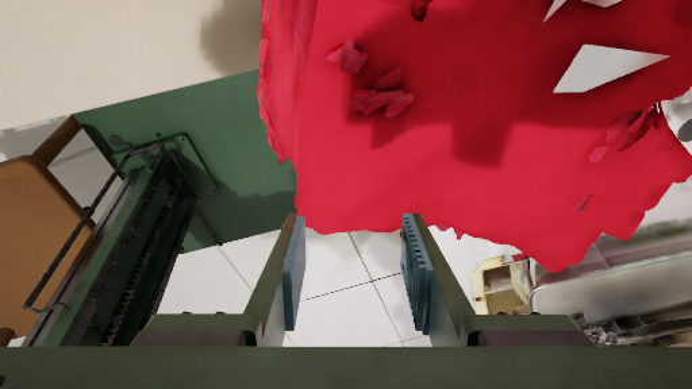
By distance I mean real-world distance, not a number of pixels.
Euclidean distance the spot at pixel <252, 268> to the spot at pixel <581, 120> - 57.4 inches
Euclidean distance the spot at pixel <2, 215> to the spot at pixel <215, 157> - 16.4 inches
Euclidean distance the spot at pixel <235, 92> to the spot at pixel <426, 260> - 33.2 inches
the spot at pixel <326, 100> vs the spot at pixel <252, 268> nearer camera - the spot at pixel <326, 100>
